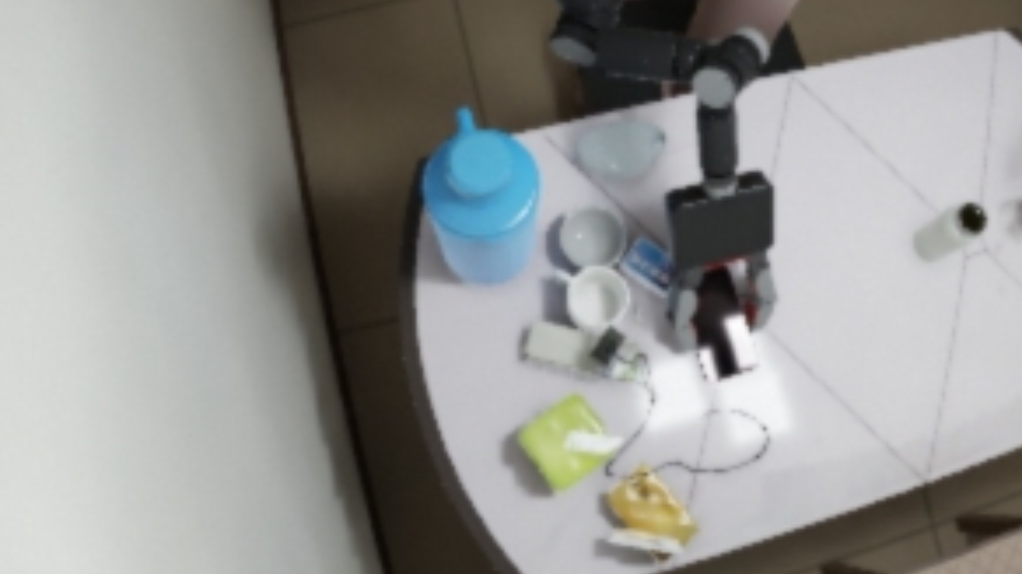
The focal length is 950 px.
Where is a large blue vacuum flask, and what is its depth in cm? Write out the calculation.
Pixel: (498, 243)
Endpoints: (423, 197), (539, 197)
Size in pixels = 539 - 423 = 116 px
True size ≈ 14.0 cm
Distance from the camera = focal length × true size / size in pixels = 950 × 14.0 / 116 = 114.7 cm
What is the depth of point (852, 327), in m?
1.448
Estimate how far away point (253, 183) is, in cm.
160.8
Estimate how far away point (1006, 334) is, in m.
1.463
